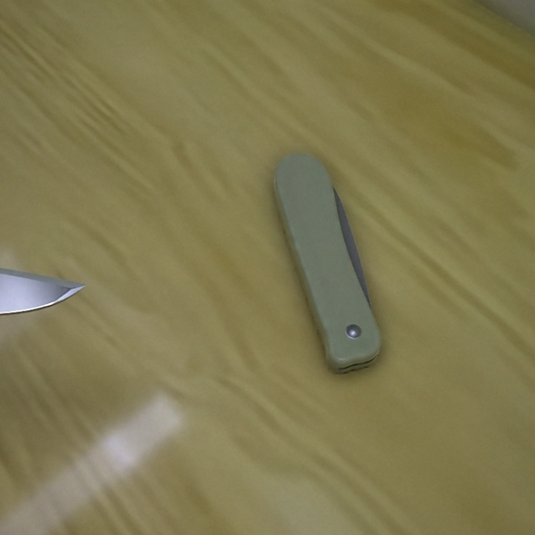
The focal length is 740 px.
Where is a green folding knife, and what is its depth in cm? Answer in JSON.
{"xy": [337, 315], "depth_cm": 27.6}
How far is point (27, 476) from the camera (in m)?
0.259
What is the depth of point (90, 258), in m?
0.308
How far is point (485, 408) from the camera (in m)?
0.264
